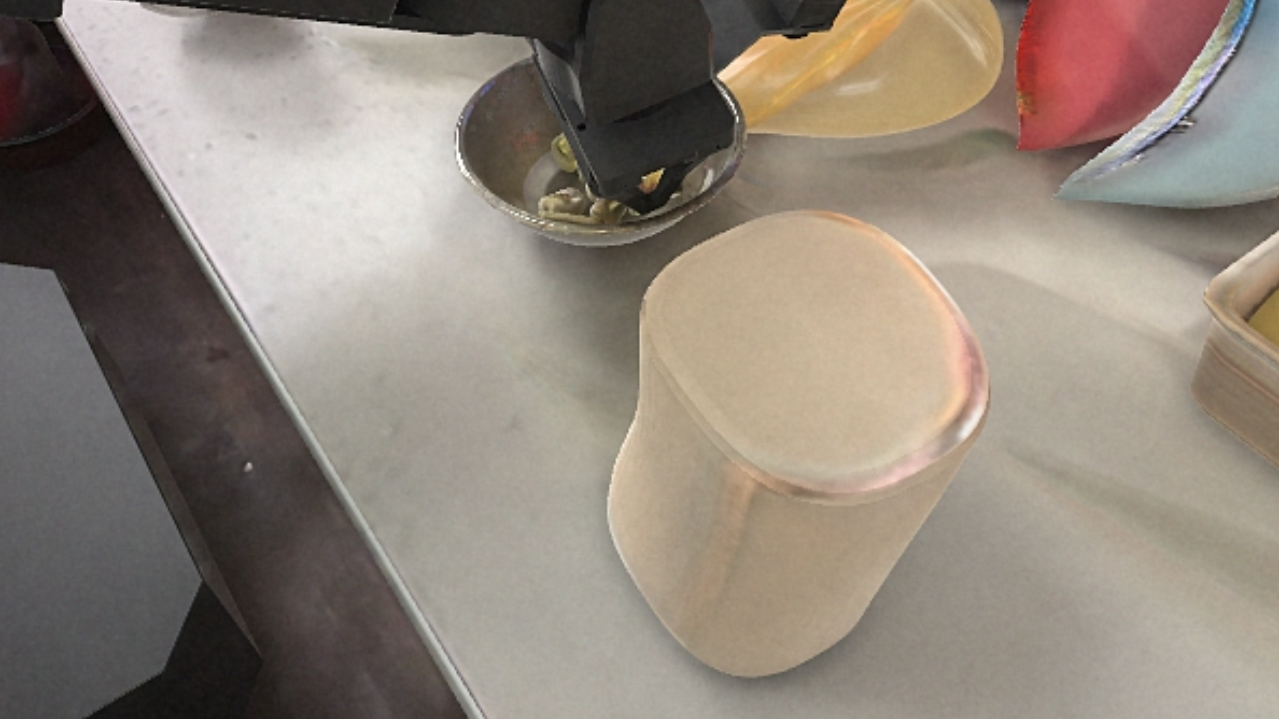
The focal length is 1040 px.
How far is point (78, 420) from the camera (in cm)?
110.0
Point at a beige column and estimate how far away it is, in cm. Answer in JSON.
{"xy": [696, 526], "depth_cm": 33.8}
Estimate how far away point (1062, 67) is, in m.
0.535
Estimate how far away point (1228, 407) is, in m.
0.455
